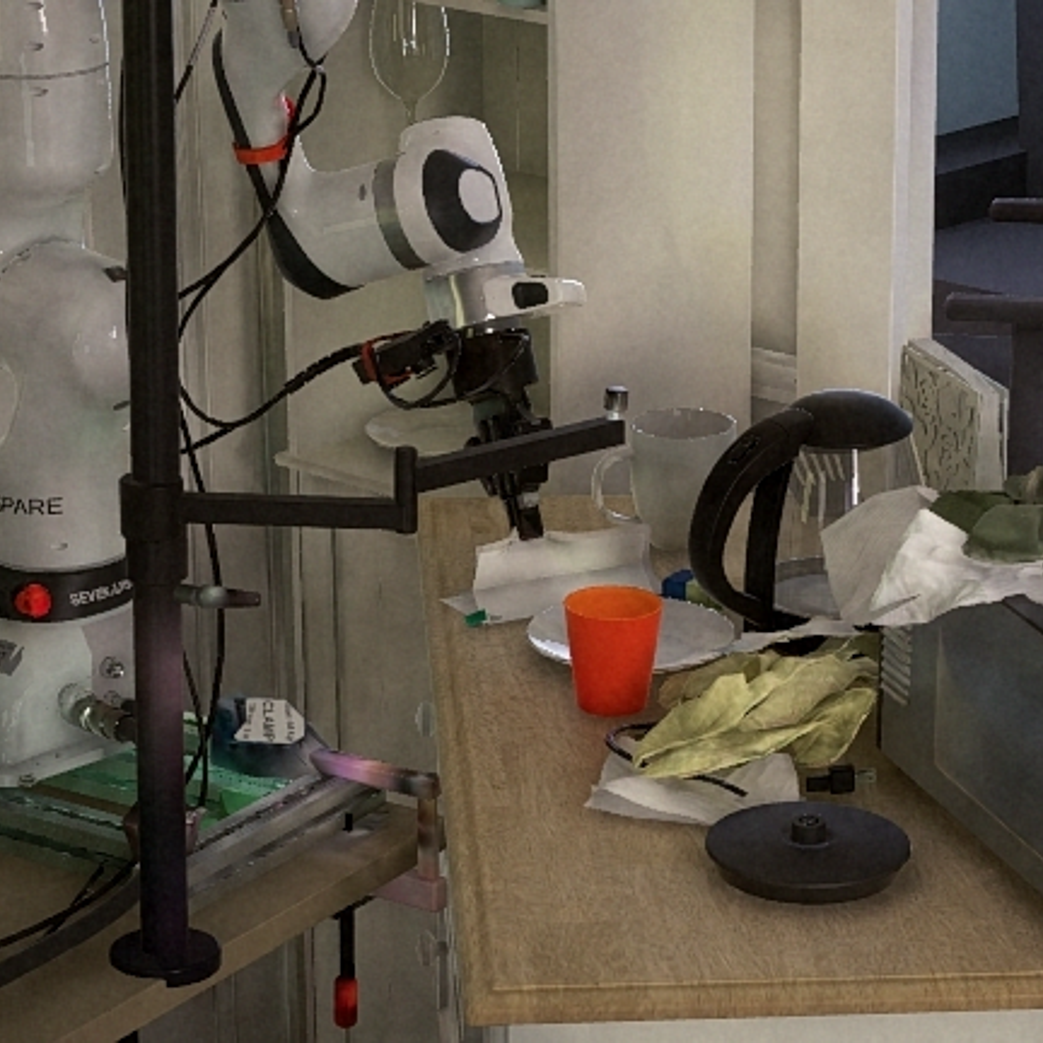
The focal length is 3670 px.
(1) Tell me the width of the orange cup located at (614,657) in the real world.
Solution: 0.2 ft
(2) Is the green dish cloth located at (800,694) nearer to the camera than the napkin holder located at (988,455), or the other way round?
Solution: the green dish cloth
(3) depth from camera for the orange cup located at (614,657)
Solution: 9.4 ft
